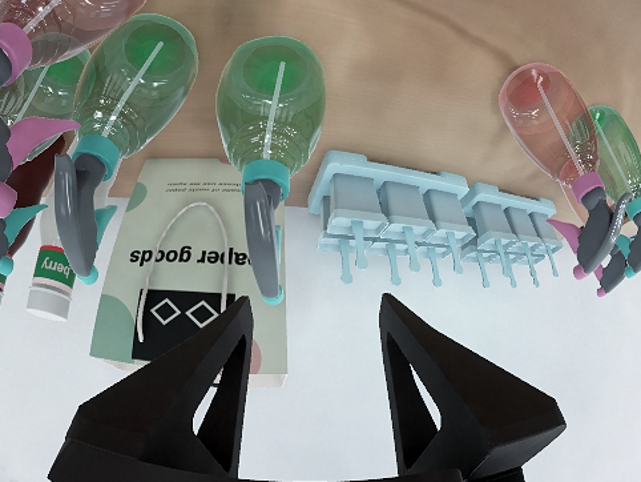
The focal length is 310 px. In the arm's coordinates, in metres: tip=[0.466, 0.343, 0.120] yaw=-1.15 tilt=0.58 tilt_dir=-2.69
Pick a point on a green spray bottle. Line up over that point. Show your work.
Green spray bottle: pixel (263, 113)
Where the gripper would land: (304, 35)
Error right in the picture ≈ -0.027 m
Error up in the picture ≈ -0.006 m
Picture right, in the arm's axes = (cos(yaw), sin(yaw)) = (cos(-1.15), sin(-1.15)) = (0.408, -0.913)
Picture up, in the arm's axes = (-sin(yaw), cos(yaw)) = (0.913, 0.408)
Move = error right × picture right + error up × picture up = -0.027 × (0.408, -0.913) + (-0.006) × (0.913, 0.408) = (-0.016, 0.022) m
New position = tip + move = (0.466, 0.343) + (-0.016, 0.022) = (0.450, 0.365) m
Length of the move = √((-0.016)² + 0.022²) = 0.027 m
Lined up before moving (within 0.02 m)? 0.027 ≥ 0.02, so no
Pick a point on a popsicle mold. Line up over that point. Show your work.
Popsicle mold: pixel (402, 231)
Where the gripper would land: (304, 35)
Error right in the picture ≈ 0.107 m
Error up in the picture ≈ -0.201 m
Picture right, in the arm's axes = (cos(yaw), sin(yaw)) = (cos(-1.15), sin(-1.15)) = (0.408, -0.913)
Picture up, in the arm's axes = (-sin(yaw), cos(yaw)) = (0.913, 0.408)
Move = error right × picture right + error up × picture up = 0.107 × (0.408, -0.913) + (-0.201) × (0.913, 0.408) = (-0.140, -0.180) m
New position = tip + move = (0.466, 0.343) + (-0.140, -0.180) = (0.326, 0.163) m
Length of the move = √((-0.140)² + (-0.180)²) = 0.228 m
Lined up before moving (within 0.02 m)? 0.228 ≥ 0.02, so no
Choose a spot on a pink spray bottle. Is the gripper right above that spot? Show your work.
Pink spray bottle: pixel (544, 132)
Where the gripper would land: (304, 35)
Error right in the picture ≈ 0.197 m
Error up in the picture ≈ -0.022 m
Picture right, in the arm's axes = (cos(yaw), sin(yaw)) = (cos(-1.15), sin(-1.15)) = (0.408, -0.913)
Picture up, in the arm's axes = (-sin(yaw), cos(yaw)) = (0.913, 0.408)
Move = error right × picture right + error up × picture up = 0.197 × (0.408, -0.913) + (-0.022) × (0.913, 0.408) = (0.060, -0.189) m
New position = tip + move = (0.466, 0.343) + (0.060, -0.189) = (0.526, 0.154) m
Length of the move = √(0.060² + (-0.189)²) = 0.198 m
Lined up (within 0.02 m)? 0.198 ≥ 0.02, so no
